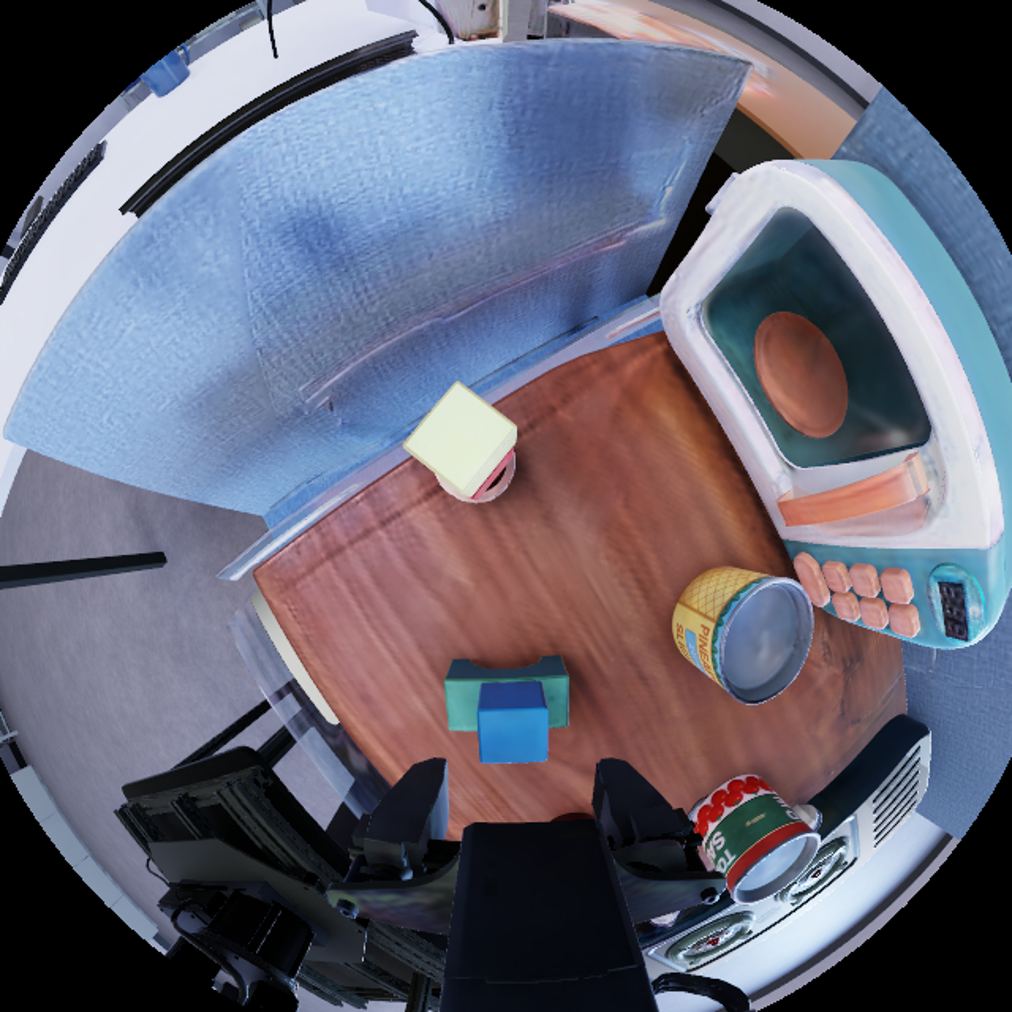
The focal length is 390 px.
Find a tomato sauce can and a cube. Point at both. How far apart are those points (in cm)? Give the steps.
Tomato sauce can: at (767, 853), depth ≈ 12.3 cm
Cube: at (472, 437), depth ≈ 13.4 cm
Gap in the image plane ≈ 27.8 cm
Depth gap = 13.4 - 12.3 = 1.1 cm
Distance = √(gap in the image plane² + depth gap²) = √(27.8² + 1.1²) = 27.8 cm
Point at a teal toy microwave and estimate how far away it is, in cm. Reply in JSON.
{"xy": [917, 506], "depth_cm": 9.2}
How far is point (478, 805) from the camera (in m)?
0.20
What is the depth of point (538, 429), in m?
0.21
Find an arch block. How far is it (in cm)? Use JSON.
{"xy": [460, 672], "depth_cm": 18.3}
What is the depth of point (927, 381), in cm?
6.6
